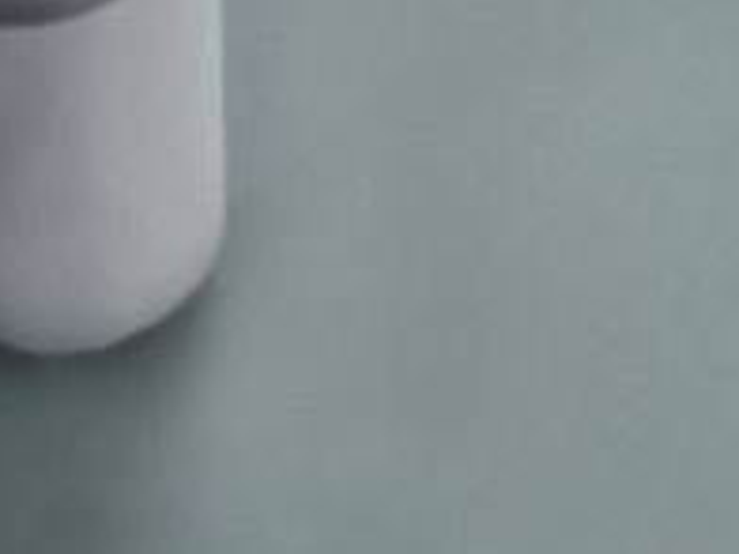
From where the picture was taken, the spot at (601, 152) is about 0.21 m away.
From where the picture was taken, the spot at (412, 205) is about 0.21 m away.
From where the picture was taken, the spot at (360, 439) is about 0.20 m away.
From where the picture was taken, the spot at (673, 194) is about 0.21 m away.
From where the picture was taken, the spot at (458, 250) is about 0.21 m away.
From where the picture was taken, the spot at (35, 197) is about 0.17 m away.
